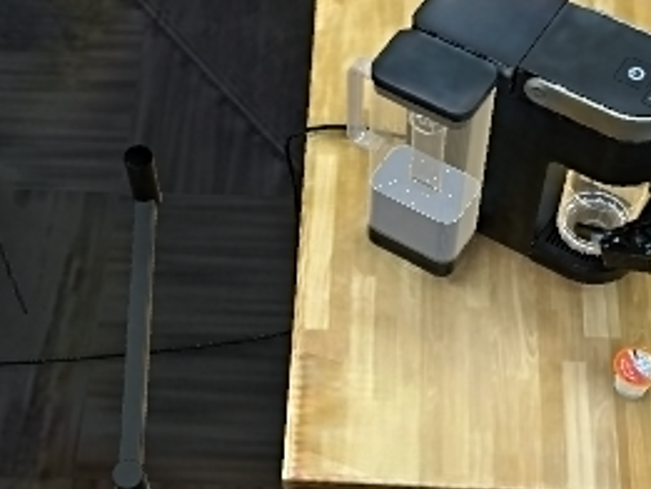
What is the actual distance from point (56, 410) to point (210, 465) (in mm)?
301

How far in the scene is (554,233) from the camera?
1613 millimetres

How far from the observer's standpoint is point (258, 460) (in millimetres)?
2288

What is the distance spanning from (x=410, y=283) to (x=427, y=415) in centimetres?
17.7

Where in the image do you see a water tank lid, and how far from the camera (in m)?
(447, 83), 1.382 m

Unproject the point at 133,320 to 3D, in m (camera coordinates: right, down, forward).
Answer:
(-0.151, 0.060, 1.040)

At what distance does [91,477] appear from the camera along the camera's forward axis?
227.3 cm

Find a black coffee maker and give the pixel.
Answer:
[622, 108]

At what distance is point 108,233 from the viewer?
2.558 m

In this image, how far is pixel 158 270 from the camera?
2.509 meters

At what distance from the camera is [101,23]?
2863 mm

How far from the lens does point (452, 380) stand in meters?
1.539

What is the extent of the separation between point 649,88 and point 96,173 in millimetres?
1487

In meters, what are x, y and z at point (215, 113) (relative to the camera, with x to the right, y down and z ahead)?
(-0.224, -0.265, 2.718)

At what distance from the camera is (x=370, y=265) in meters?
1.628

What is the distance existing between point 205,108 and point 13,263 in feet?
1.678
